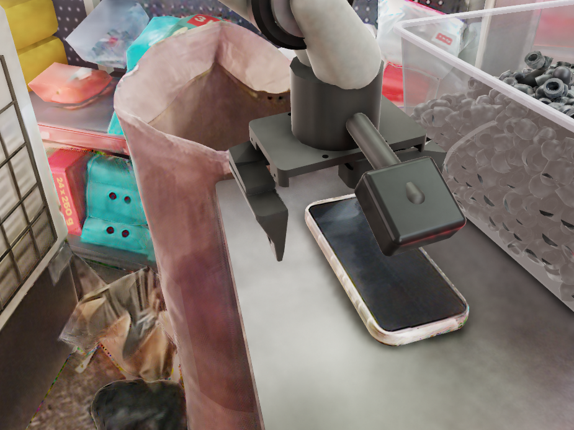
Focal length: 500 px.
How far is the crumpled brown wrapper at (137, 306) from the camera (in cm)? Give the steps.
Actual size ≈ 21.5 cm
Edge pixels: (114, 359), (154, 272)
Apparent size = √((154 - 114)² + (359 - 272)²) = 96 px
Distance from the camera = focal length × actual size / apparent size = 500 × 21.5 / 96 = 112.0 cm
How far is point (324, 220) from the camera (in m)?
0.444
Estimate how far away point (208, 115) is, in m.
0.918
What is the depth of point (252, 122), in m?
0.345
